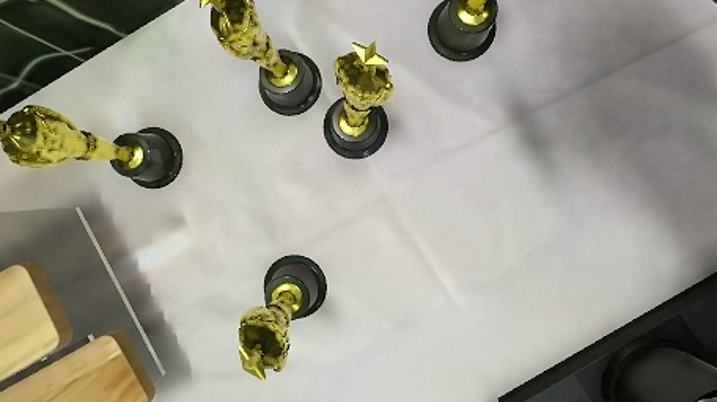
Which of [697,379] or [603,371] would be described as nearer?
[697,379]

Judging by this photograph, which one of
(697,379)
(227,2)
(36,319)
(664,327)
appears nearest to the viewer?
(227,2)

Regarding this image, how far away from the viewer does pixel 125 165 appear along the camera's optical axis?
0.872ft

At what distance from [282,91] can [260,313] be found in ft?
0.50

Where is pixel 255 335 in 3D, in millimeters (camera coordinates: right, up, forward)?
(-49, -61, 177)

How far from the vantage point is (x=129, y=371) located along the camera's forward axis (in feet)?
0.81

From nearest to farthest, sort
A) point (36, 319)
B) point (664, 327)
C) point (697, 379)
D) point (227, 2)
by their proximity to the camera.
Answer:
point (227, 2)
point (36, 319)
point (697, 379)
point (664, 327)

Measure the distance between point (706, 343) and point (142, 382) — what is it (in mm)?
375

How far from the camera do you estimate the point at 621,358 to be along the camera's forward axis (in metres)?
0.28

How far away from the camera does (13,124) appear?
17.6cm

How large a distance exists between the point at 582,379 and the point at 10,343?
14.16 inches

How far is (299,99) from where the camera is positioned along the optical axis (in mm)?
285

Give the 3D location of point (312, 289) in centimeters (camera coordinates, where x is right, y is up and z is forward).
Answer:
(-3.6, -6.3, 28.0)

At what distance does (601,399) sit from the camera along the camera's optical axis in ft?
0.93

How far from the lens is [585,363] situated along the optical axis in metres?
0.28

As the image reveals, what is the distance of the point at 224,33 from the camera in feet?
0.57

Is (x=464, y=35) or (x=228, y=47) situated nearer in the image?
(x=228, y=47)

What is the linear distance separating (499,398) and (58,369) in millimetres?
310

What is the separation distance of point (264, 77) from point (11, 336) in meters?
0.22

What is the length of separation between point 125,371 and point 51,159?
143 millimetres

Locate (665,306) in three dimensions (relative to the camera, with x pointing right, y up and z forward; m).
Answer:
(0.214, -0.074, 0.296)

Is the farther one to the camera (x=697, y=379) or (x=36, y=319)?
(x=697, y=379)

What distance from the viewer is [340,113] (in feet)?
0.86
